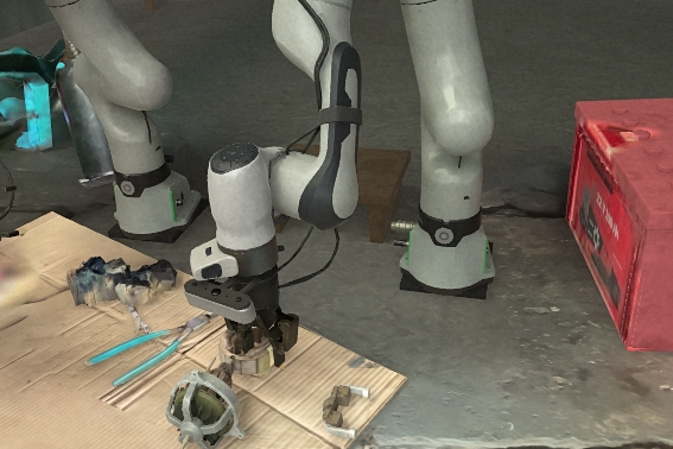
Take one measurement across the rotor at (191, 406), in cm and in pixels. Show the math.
True span ≈ 10.1 cm
Edges: (166, 411), (237, 399)
Apparent span = √((237 − 166)² + (411 − 399)²) = 72 px
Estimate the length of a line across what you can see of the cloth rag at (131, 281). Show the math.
True span ≈ 20.5 cm
Edges: (67, 281), (175, 281)
Apparent span = 175 − 67 = 108 px
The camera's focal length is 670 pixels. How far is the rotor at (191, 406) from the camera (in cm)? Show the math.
Depth = focal length × true span ÷ apparent span = 670 × 10.1 ÷ 72 = 94.0 cm
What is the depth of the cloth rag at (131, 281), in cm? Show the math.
Depth = focal length × true span ÷ apparent span = 670 × 20.5 ÷ 108 = 127.2 cm
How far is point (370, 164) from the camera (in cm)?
153.9
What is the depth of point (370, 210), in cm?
143.8
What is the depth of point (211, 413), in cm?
95.4
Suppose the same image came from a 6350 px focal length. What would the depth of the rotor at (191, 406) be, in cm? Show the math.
Depth = focal length × true span ÷ apparent span = 6350 × 10.1 ÷ 72 = 890.8 cm
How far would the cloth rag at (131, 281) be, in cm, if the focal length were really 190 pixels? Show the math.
Depth = focal length × true span ÷ apparent span = 190 × 20.5 ÷ 108 = 36.1 cm
